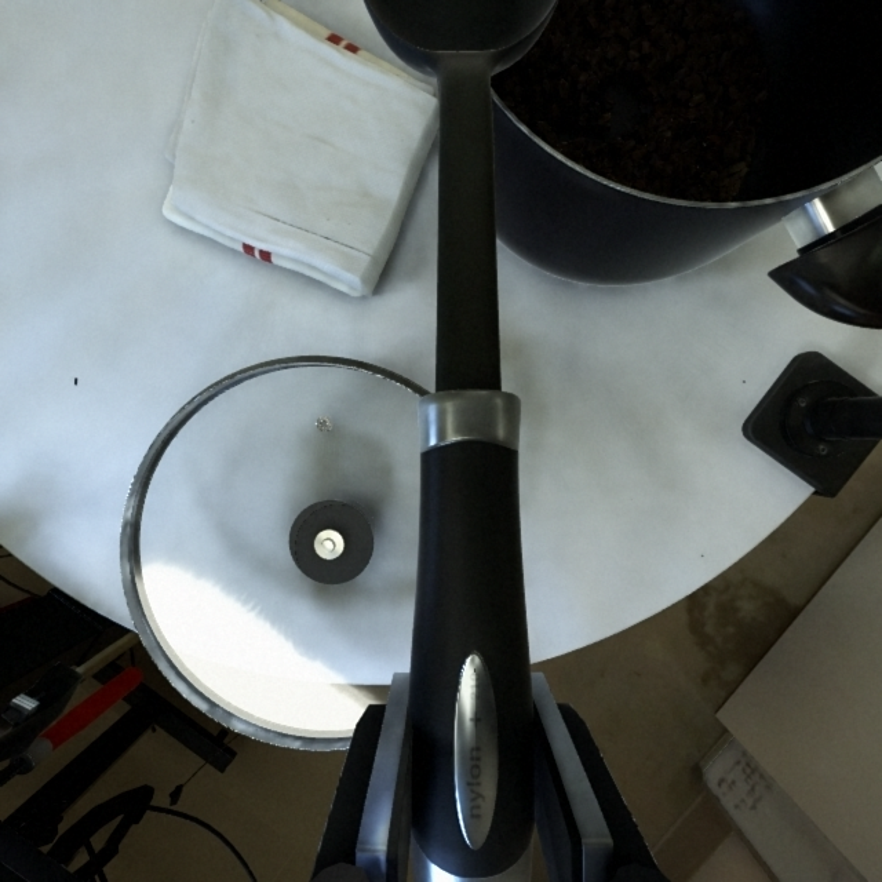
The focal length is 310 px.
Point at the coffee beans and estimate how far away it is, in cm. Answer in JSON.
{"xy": [731, 61], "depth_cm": 21.3}
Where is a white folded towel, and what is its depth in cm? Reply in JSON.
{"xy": [281, 177], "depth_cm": 21.4}
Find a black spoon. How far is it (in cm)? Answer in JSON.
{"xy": [488, 760], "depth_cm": 6.0}
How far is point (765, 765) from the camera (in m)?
0.829
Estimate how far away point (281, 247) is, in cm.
21.4
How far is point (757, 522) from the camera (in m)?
0.239
